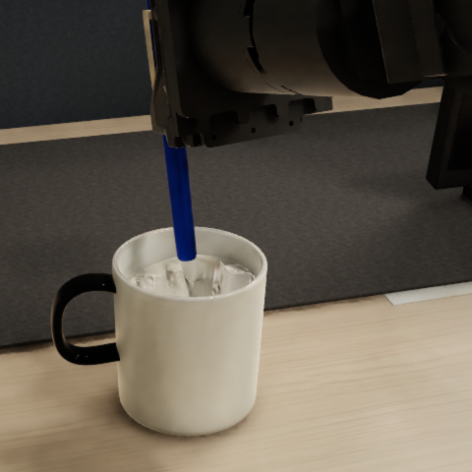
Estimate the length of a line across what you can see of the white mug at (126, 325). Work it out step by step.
True size ≈ 11.2 cm
Edge pixels: (51, 319), (261, 337)
Size in pixels = √((261 - 51)² + (337 - 319)²) = 211 px
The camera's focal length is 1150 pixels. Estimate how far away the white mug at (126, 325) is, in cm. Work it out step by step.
Distance from the camera = focal length · true size / size in pixels = 1150 · 11.2 / 211 = 61.0 cm
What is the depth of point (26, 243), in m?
0.814
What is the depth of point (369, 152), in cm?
97.1
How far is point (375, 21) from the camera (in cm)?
40.7
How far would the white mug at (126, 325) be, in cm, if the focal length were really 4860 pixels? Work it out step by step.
Distance from the camera = focal length · true size / size in pixels = 4860 · 11.2 / 211 = 258.0 cm
